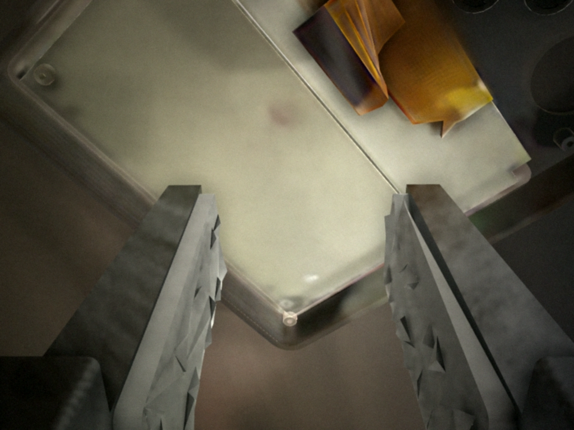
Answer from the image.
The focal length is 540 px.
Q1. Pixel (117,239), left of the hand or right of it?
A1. Looks like left.

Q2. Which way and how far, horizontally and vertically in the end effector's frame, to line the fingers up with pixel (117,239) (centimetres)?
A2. Shift 4.1 centimetres left and 2.2 centimetres down.

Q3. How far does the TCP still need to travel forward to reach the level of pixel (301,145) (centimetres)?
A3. About 3.3 centimetres.

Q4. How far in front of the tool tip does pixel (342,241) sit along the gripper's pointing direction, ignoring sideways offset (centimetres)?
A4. It's 3.6 centimetres.

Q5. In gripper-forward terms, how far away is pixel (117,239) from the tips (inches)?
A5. 1.6 inches more.

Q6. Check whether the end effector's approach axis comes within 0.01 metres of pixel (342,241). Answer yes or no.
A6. No

